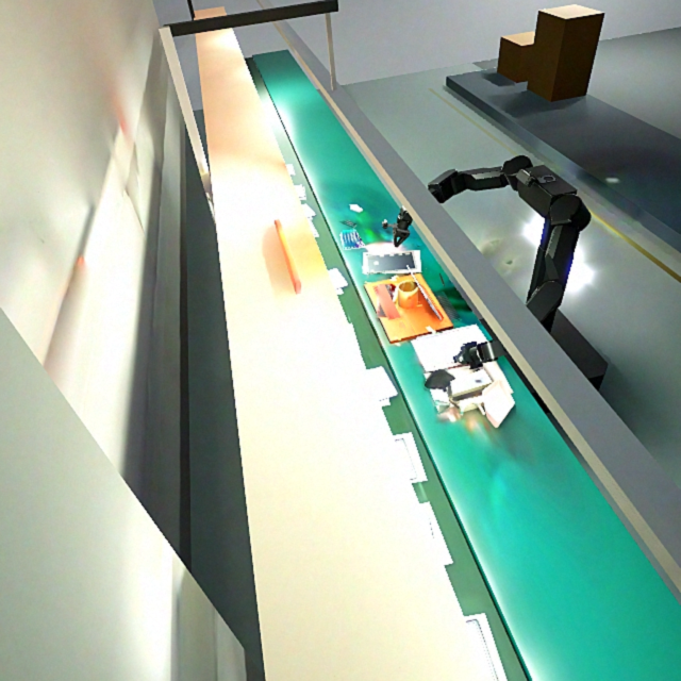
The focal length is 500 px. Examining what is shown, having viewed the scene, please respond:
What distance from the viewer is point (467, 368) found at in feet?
6.578

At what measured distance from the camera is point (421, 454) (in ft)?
5.768

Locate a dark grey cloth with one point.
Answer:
(442, 381)

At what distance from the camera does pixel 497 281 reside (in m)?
1.156

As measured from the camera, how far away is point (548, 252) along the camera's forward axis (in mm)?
1909

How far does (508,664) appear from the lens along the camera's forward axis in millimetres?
1279

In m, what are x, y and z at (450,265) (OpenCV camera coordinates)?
(0.275, -0.188, 1.249)

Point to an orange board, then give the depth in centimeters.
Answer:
[418,317], 224.0 centimeters

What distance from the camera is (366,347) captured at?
218.3cm

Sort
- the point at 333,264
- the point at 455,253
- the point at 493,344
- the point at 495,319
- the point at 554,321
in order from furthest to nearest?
the point at 554,321, the point at 333,264, the point at 493,344, the point at 455,253, the point at 495,319

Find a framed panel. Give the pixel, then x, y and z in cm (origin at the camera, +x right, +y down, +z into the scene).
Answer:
[394, 261], at (28.0, -41.3, 260.1)

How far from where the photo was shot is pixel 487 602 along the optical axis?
138.9cm

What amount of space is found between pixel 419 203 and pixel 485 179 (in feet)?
3.439

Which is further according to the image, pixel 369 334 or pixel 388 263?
pixel 388 263

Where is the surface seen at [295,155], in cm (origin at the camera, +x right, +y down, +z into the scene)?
(-34.3, -139.9, 378.3)

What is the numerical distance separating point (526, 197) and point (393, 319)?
77.8cm

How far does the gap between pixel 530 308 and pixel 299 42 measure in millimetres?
2321

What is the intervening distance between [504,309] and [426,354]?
3.229ft

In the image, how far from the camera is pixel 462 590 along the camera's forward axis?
1420mm

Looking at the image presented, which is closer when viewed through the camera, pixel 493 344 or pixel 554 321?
pixel 493 344
